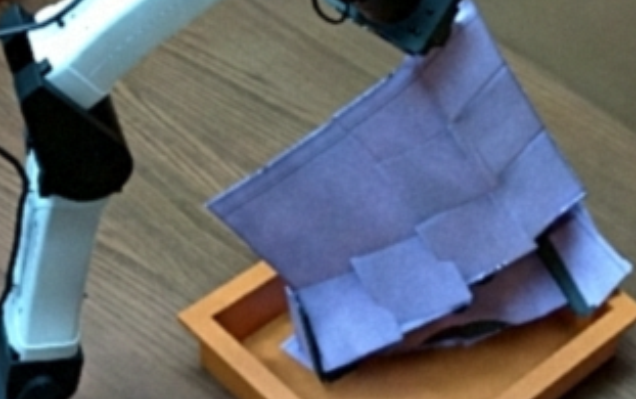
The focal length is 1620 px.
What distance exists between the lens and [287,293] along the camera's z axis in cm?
155.4

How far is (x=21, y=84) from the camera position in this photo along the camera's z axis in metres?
1.151

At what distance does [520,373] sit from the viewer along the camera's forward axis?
1.581 meters

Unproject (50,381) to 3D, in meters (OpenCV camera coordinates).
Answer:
(-0.224, 0.153, 1.377)

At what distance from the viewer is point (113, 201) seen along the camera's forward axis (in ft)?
5.688

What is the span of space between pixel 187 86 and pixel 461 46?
21.74 inches

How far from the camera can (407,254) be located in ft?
4.909

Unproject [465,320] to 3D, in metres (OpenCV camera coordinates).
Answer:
(0.144, 0.118, 1.582)

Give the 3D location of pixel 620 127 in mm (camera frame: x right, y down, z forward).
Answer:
(345, -82, 1834)

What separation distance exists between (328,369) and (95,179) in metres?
0.400

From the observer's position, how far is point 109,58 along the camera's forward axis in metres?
1.164

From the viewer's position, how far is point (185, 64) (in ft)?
6.188

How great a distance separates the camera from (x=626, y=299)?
1.562 metres

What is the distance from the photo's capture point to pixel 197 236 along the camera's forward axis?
5.585 ft
